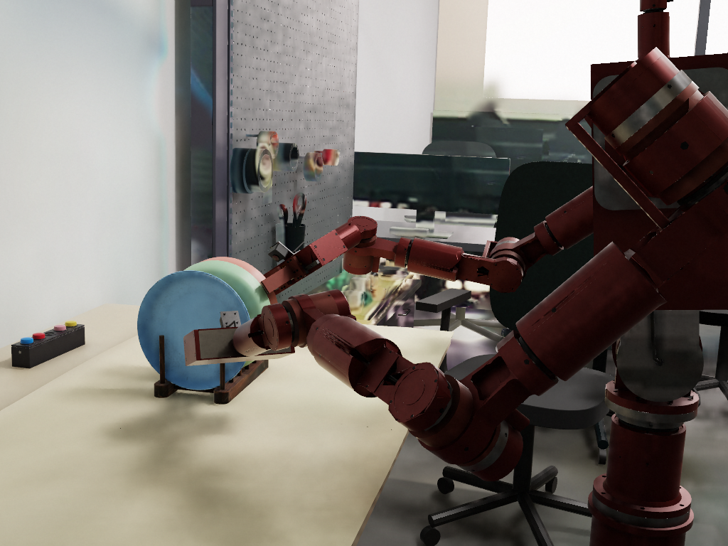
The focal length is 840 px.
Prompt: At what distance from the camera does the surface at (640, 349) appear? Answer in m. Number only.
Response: 1.106

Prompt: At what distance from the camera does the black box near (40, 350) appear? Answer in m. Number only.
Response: 1.488

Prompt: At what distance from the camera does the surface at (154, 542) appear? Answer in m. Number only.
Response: 0.887

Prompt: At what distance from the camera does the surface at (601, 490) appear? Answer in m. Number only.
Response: 1.206

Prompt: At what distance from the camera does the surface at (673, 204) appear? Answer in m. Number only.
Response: 0.966

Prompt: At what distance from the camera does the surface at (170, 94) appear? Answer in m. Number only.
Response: 2.271

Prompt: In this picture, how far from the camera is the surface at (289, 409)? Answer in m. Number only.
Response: 1.304

